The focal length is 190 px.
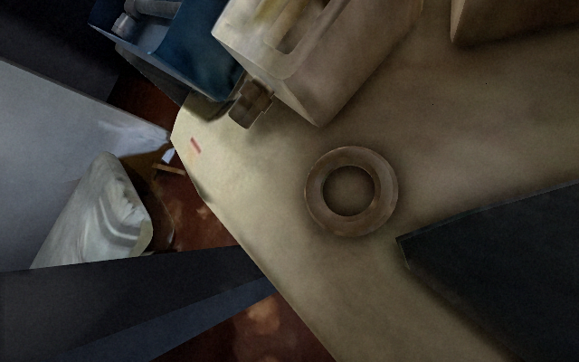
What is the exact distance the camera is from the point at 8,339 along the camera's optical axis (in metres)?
0.212

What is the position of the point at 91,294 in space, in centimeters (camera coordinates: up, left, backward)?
(-17.6, 30.6, -29.1)

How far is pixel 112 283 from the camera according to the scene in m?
0.320

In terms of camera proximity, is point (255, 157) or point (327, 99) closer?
point (327, 99)

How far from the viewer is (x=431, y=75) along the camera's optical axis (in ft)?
0.236

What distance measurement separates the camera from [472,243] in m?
0.048

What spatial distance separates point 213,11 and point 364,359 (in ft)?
0.541

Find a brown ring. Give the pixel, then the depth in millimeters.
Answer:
[344, 223], 70 millimeters

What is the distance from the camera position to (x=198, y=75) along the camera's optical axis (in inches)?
4.25

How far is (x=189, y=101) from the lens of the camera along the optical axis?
6.14 inches

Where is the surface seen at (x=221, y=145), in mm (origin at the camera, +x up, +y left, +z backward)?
(24, 45, -124)

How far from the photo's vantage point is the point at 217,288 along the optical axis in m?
0.435

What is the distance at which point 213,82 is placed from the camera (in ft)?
0.376

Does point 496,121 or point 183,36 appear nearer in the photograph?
point 496,121

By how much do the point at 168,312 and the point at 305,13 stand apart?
0.450 meters

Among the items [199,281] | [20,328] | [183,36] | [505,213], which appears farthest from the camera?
[199,281]

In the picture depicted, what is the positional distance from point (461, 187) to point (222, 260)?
57.0 cm

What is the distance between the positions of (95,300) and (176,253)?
16.9cm
